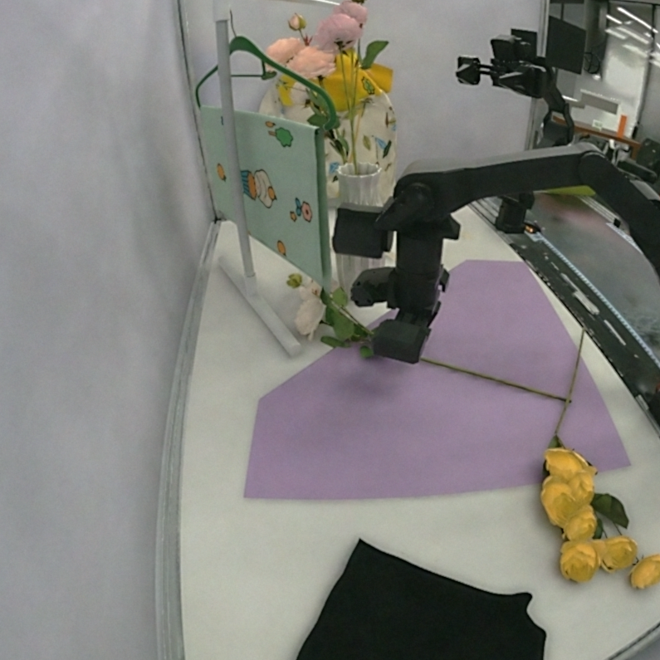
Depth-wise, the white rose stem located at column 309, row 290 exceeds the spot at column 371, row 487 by 23 centimeters.
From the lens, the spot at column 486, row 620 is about 27 centimeters away.
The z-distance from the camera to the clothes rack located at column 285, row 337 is 58 centimeters.
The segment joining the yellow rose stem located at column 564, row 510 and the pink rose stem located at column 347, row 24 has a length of 69 centimeters.
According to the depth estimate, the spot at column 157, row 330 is 56 centimeters from the camera.
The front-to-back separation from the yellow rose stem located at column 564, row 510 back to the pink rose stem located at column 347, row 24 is 9 centimeters.
